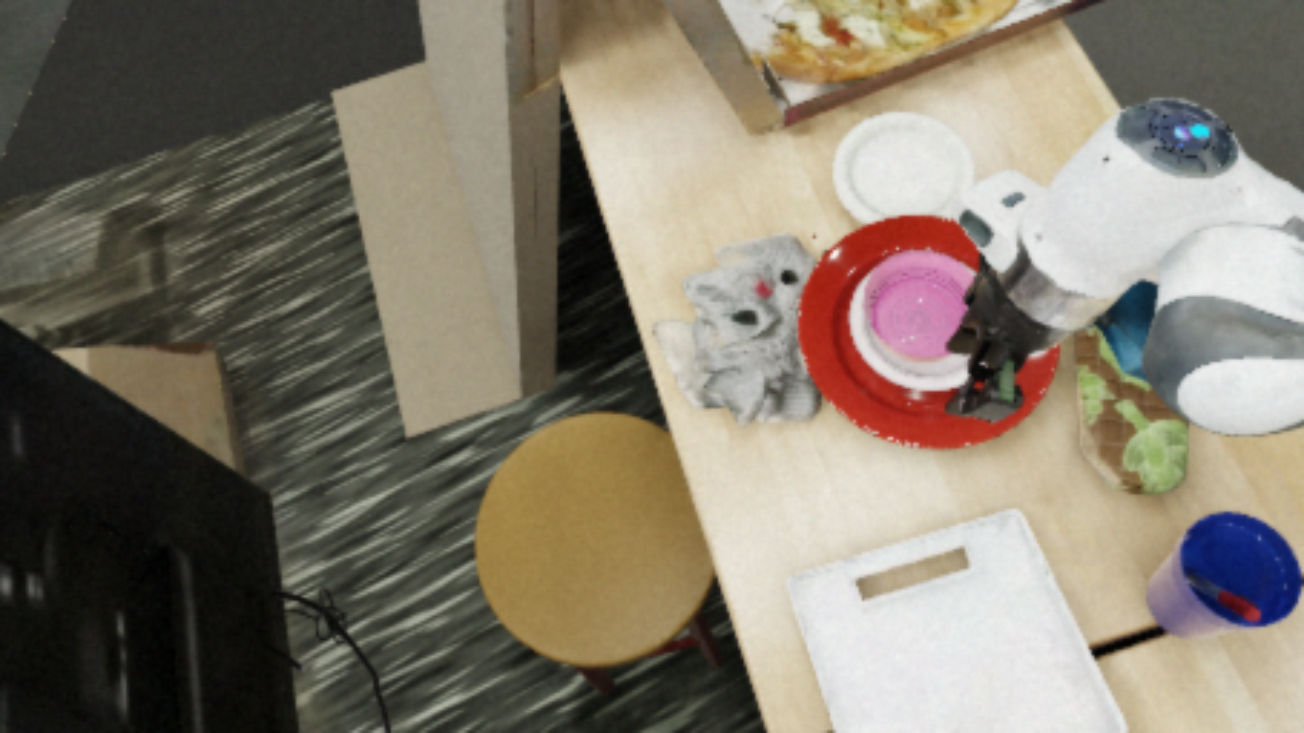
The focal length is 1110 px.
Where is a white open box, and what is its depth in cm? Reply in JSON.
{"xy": [940, 728], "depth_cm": 96.0}
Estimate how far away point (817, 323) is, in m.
1.153
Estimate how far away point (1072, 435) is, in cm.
108.2
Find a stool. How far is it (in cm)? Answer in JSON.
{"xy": [584, 584], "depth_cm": 139.2}
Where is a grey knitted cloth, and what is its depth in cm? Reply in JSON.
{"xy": [730, 363], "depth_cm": 115.6}
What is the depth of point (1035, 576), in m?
1.020
